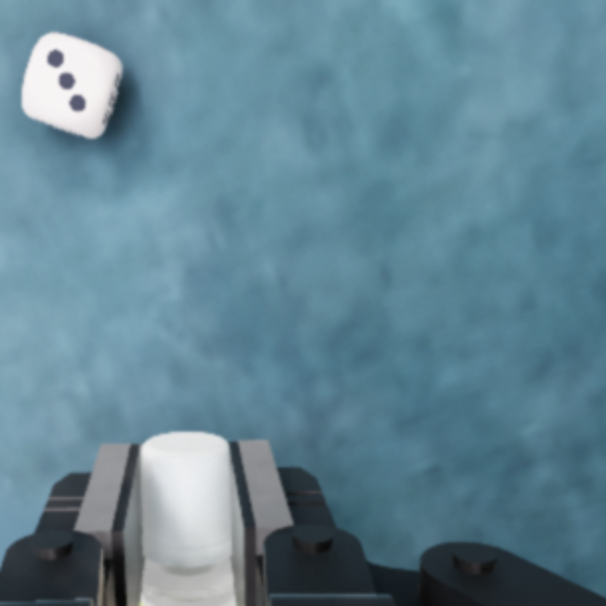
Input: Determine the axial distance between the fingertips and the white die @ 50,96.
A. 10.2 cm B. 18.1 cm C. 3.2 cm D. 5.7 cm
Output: D
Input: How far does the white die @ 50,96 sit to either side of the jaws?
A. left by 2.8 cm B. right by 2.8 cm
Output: A
